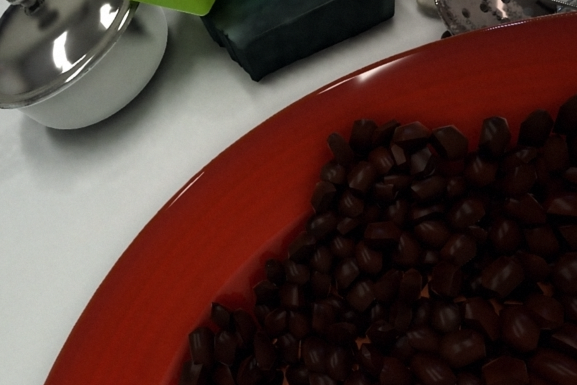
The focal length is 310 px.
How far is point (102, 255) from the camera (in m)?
0.127
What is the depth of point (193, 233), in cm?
9.2
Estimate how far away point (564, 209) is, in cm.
7.1
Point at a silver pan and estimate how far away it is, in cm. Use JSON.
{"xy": [95, 90], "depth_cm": 13.6}
